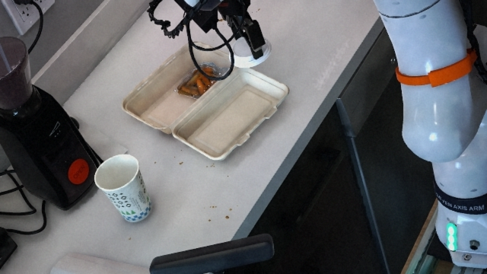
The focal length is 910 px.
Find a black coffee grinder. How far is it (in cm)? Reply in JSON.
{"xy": [34, 134], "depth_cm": 170.9}
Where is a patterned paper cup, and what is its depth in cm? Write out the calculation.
Pixel: (112, 180)
Edge pixels: (106, 160), (150, 212)
Apparent size = √((150 − 106)² + (212 − 160)²) = 68 px
True size ≈ 13.2 cm
Distance = focal length × true size ÷ apparent size = 910 × 13.2 ÷ 68 = 176.6 cm
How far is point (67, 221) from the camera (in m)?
1.803
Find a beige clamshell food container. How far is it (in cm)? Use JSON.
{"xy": [224, 117], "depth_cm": 187.3}
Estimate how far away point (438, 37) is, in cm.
127.4
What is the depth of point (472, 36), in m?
1.315
